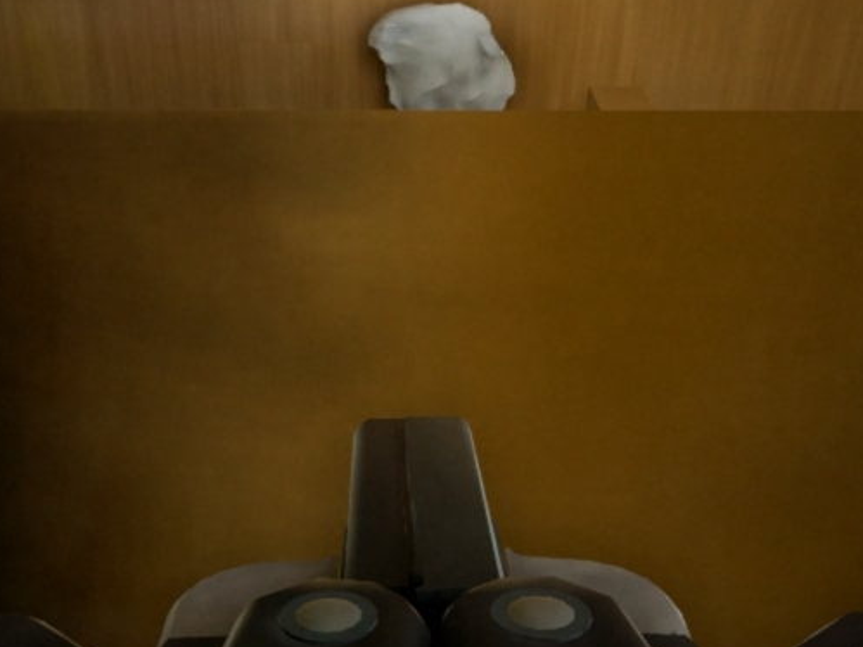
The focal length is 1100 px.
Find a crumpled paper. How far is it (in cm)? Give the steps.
Pixel: (412, 42)
Edge pixels: (378, 57), (506, 57)
Size in pixels = 506 − 378 = 128 px
Physical size ≈ 10.0 cm
Depth = focal length × physical size / size in pixels = 1100 × 10.0 / 128 = 85.9 cm
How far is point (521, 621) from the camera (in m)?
0.062
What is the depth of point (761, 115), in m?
0.224
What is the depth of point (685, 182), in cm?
19.7
